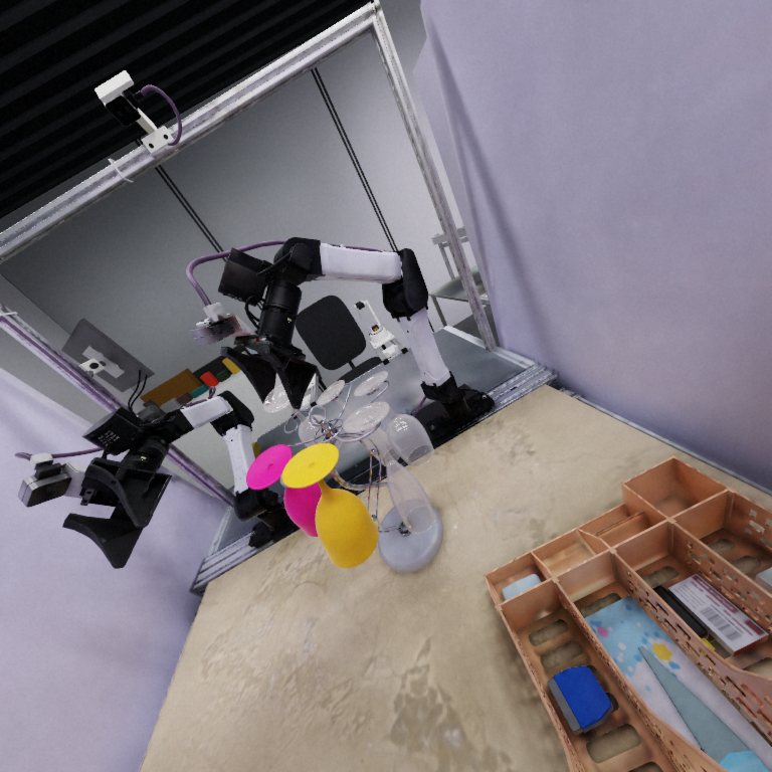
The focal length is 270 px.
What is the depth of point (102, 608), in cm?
59.0
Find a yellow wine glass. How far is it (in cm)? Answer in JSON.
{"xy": [343, 528], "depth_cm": 36.2}
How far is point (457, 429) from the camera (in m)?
0.78
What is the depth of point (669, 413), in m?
0.49
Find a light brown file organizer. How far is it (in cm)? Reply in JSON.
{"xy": [623, 547], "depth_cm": 34.2}
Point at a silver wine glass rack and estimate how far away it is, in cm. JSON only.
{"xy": [404, 556], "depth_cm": 53.0}
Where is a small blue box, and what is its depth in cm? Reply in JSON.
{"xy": [578, 691], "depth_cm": 30.7}
